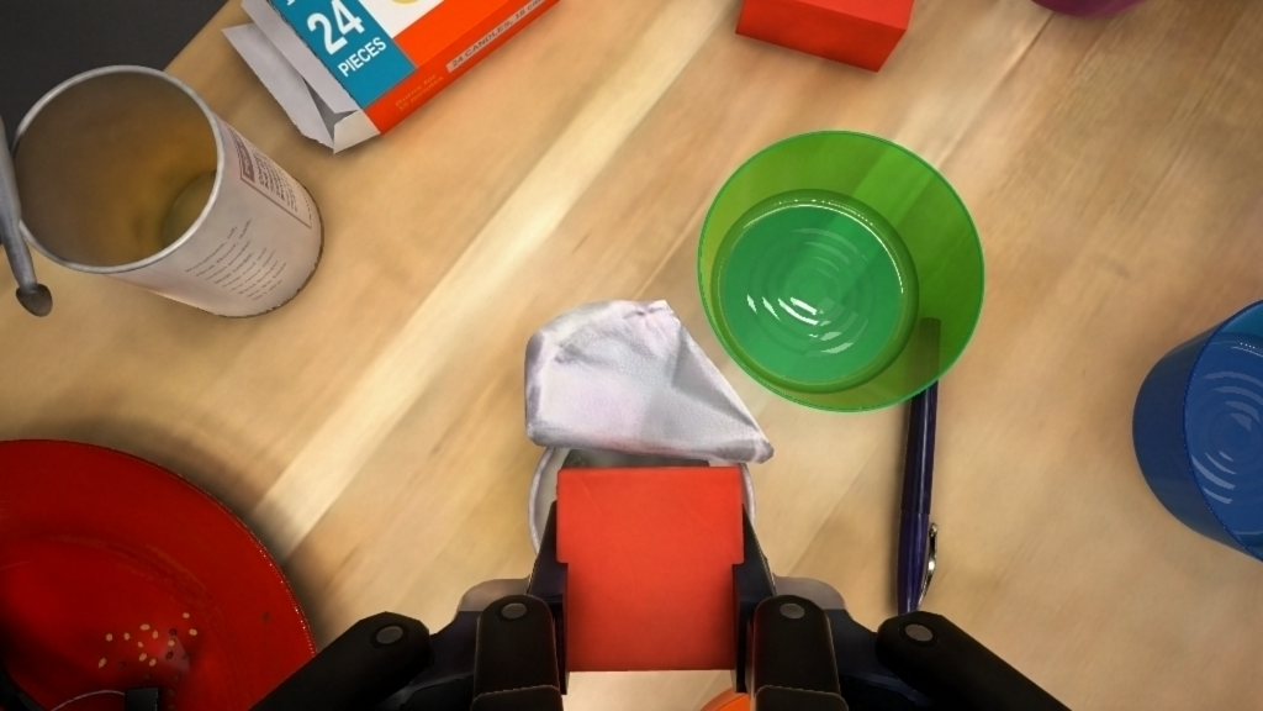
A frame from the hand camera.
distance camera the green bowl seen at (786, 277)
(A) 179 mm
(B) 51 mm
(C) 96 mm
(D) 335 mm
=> (D) 335 mm
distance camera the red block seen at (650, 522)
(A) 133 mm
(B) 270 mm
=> (A) 133 mm
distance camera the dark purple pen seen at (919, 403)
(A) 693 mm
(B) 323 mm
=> (B) 323 mm
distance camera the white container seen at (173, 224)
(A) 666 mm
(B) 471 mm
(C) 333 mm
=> (C) 333 mm
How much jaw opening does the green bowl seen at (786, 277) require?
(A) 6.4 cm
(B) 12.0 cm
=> (B) 12.0 cm
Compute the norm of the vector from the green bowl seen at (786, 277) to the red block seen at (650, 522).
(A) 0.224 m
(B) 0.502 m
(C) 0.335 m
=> (A) 0.224 m
